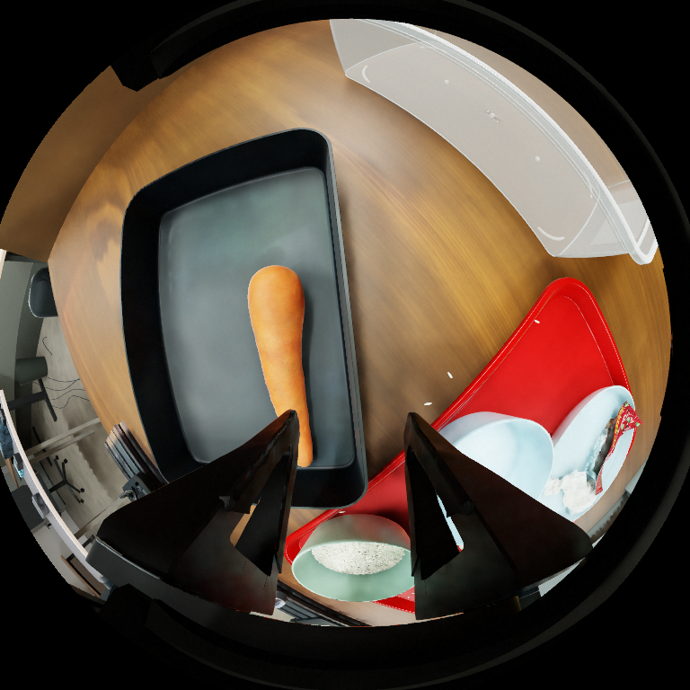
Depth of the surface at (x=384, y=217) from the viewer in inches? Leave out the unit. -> 6.8
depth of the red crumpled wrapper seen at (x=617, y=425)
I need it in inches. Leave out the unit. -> 6.0
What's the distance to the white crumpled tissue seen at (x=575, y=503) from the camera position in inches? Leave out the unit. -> 6.6
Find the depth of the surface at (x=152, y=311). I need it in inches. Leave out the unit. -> 7.1
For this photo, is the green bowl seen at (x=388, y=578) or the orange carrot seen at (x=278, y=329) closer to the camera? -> orange carrot
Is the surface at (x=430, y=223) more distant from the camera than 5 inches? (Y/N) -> Y
